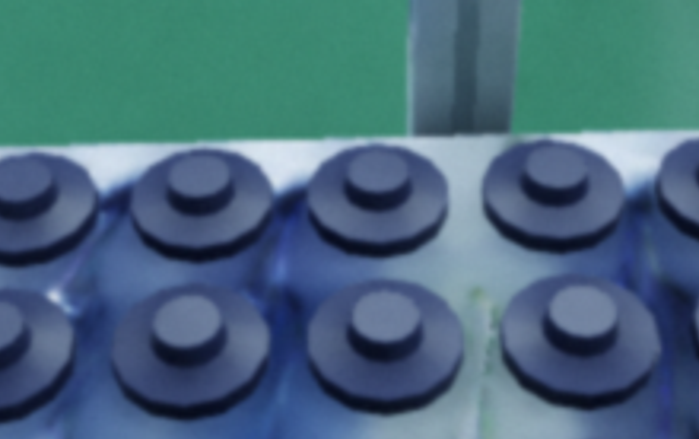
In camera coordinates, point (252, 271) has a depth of 0.484 m.
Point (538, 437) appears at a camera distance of 0.435 m.
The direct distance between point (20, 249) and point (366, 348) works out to 0.125 m.
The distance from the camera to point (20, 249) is 0.481 m.
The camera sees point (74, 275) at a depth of 0.484 m.
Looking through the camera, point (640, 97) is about 0.699 m away.
